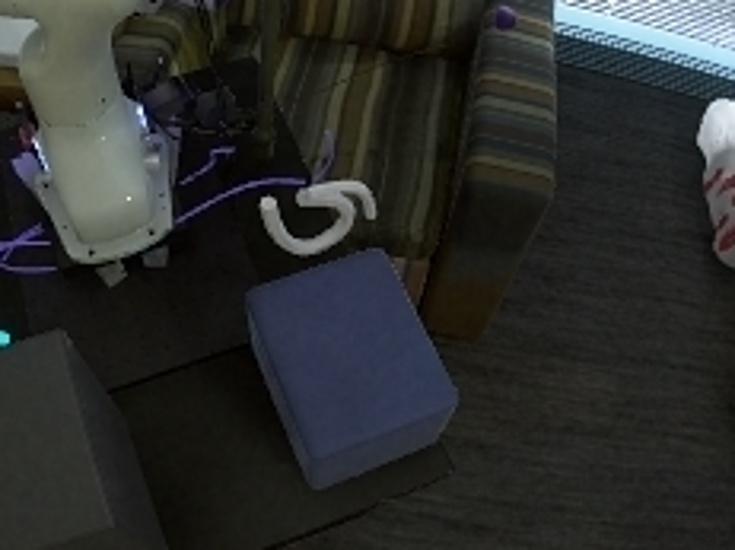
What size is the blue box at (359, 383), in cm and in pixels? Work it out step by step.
True span: about 23.1 cm
Edge pixels: (313, 267), (390, 460)
Apparent span = sqrt((390 - 313)^2 + (460 - 267)^2) = 208 px
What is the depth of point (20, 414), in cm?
54.3
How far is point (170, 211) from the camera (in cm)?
87.3
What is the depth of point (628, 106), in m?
2.21
